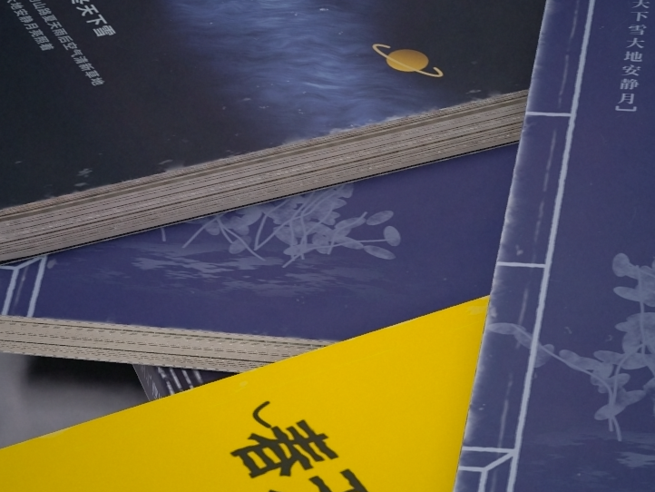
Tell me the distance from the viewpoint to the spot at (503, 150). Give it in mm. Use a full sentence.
The spot at (503, 150) appears at a camera distance of 592 millimeters.

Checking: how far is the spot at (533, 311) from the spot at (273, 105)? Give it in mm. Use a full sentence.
The spot at (533, 311) and the spot at (273, 105) sit about 92 millimeters from each other.

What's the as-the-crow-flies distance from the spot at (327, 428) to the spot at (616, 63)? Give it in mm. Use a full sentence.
The real-world distance between the spot at (327, 428) and the spot at (616, 63) is approximately 110 millimeters.

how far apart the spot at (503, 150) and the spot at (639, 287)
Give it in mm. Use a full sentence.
Taking depth into account, the spot at (503, 150) and the spot at (639, 287) are 85 millimeters apart.

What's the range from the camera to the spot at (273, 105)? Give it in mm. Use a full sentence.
The camera is separated from the spot at (273, 105) by 578 millimeters.

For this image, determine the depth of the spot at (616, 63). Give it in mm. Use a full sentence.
The spot at (616, 63) appears at a camera distance of 569 millimeters.

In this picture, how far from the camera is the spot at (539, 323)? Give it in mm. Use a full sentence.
The spot at (539, 323) has a depth from the camera of 508 millimeters.

